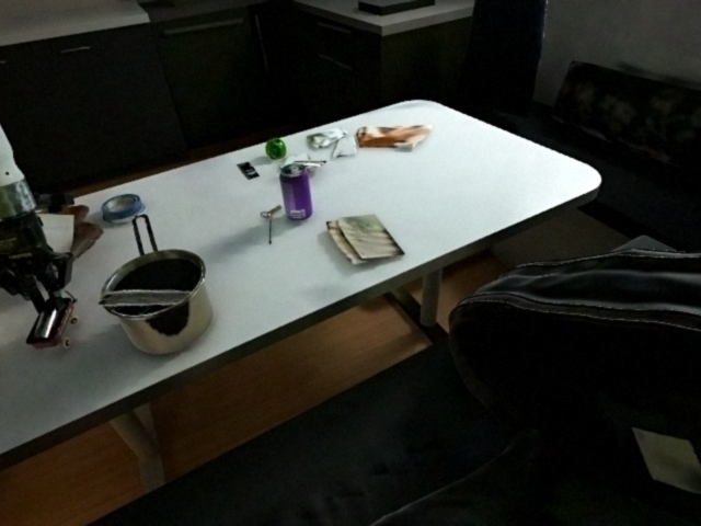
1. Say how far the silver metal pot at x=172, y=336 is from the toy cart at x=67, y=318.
219 mm.
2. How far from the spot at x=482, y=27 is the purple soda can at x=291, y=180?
1311 mm.
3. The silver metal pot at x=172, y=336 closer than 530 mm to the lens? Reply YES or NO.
NO.
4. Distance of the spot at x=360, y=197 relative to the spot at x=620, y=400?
702 mm.
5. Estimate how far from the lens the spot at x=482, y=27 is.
1764 mm.
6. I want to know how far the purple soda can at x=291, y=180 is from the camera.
935 mm.
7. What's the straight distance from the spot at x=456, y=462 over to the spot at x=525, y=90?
1496 mm.
